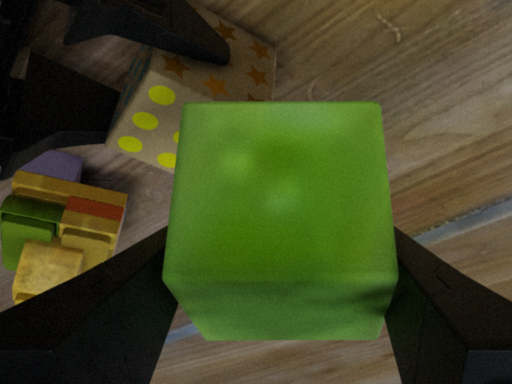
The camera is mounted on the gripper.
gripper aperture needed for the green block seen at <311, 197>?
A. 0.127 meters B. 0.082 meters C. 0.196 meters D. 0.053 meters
D.
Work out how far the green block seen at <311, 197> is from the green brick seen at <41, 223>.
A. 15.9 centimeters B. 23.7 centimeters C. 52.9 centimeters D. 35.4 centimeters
B.
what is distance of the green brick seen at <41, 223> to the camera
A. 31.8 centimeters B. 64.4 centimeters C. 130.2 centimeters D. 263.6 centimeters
A.
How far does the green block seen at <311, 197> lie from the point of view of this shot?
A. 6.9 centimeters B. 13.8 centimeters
B.
